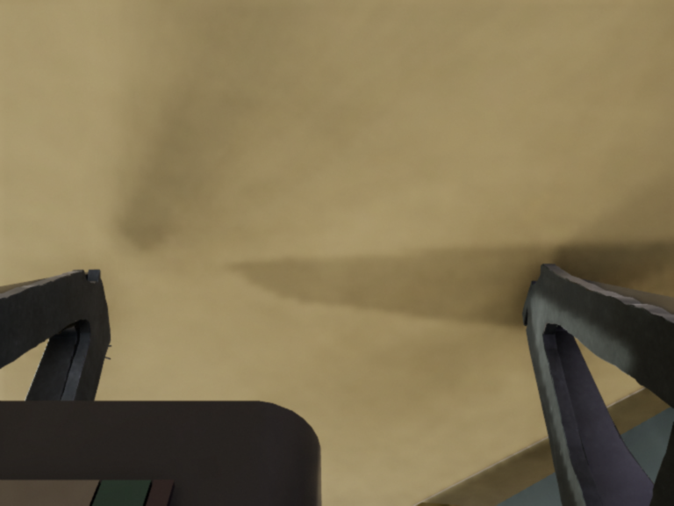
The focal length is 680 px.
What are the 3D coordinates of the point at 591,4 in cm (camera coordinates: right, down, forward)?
(3.6, -3.5, 9.5)

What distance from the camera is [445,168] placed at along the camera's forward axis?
119 mm

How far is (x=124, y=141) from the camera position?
0.401 feet

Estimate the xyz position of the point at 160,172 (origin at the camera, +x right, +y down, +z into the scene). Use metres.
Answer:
(-0.033, -0.015, 0.127)

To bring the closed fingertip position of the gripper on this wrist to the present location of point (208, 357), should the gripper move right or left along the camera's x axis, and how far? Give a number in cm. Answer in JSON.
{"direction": "left", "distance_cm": 2.8}

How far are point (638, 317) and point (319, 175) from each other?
59 mm

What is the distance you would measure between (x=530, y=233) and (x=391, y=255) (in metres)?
0.03

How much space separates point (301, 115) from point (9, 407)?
7.0cm

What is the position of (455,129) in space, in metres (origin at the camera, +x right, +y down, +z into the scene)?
(0.020, -0.020, 0.113)

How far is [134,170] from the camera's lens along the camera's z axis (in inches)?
5.00

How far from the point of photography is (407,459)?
0.20 meters

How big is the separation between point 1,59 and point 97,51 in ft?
0.06

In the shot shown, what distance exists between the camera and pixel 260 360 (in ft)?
0.55

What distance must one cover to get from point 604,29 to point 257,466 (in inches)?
3.14

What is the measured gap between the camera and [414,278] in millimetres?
141

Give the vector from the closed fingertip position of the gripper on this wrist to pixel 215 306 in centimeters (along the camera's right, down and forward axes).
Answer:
(-2.4, 0.3, 1.4)

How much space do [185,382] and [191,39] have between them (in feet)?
0.33

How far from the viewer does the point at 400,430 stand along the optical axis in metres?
0.19

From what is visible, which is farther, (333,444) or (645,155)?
(333,444)

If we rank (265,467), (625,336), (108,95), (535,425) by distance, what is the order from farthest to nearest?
1. (535,425)
2. (108,95)
3. (625,336)
4. (265,467)

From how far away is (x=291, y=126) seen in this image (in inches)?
4.56

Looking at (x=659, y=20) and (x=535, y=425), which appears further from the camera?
(x=535, y=425)

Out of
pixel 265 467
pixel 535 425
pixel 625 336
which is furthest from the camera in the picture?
pixel 535 425

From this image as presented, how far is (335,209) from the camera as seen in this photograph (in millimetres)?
129

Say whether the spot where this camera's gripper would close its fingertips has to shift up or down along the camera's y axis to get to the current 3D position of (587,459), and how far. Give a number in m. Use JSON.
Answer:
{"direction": "down", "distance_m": 0.026}

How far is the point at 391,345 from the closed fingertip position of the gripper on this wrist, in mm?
27

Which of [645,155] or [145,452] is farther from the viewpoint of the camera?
[645,155]
